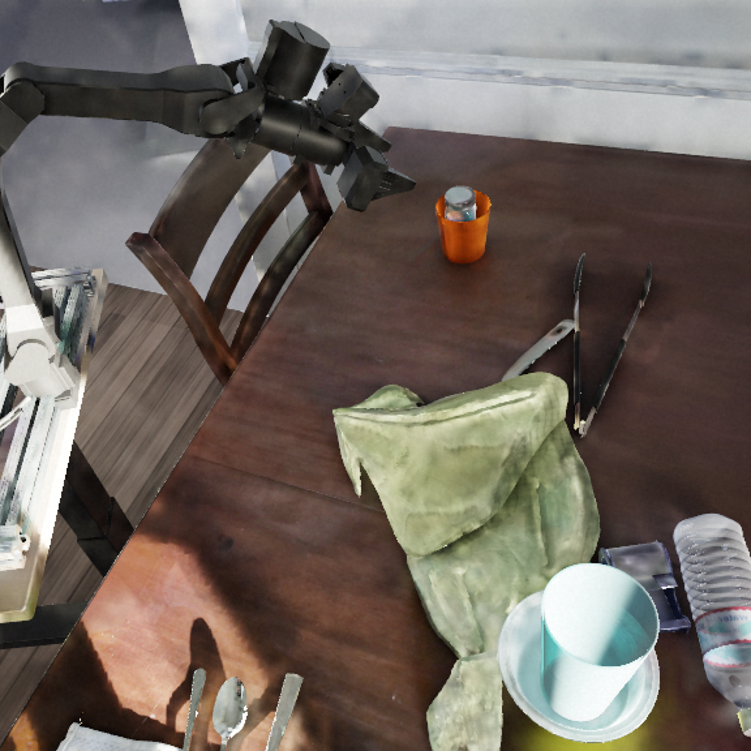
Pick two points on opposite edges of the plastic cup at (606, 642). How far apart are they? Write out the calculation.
Actual span ≈ 8.9 cm
Opposite edges: (540, 642), (655, 642)
Span in pixels = 655 - 540 = 115 px
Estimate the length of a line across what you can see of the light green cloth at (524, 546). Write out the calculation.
Actual span ≈ 19.8 cm
Opposite edges: (412, 575), (599, 528)
Span in pixels = √((599 - 412)² + (575 - 528)²) = 193 px
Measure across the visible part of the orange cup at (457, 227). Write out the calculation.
Actual span ≈ 6.8 cm
Opposite edges: (439, 231), (487, 223)
Span in pixels = √((487 - 439)² + (231 - 223)²) = 49 px
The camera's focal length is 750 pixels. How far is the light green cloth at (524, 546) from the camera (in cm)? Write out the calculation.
Distance from the camera = focal length × actual span / span in pixels = 750 × 19.8 / 193 = 76.9 cm
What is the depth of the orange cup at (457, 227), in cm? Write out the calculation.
Distance from the camera = focal length × actual span / span in pixels = 750 × 6.8 / 49 = 104.1 cm
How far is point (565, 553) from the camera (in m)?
0.76
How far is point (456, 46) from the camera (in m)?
1.24
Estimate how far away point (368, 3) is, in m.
1.24
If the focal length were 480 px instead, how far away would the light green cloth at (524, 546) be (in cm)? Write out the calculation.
Distance from the camera = focal length × actual span / span in pixels = 480 × 19.8 / 193 = 49.2 cm
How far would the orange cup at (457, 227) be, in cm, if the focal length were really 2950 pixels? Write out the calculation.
Distance from the camera = focal length × actual span / span in pixels = 2950 × 6.8 / 49 = 409.4 cm
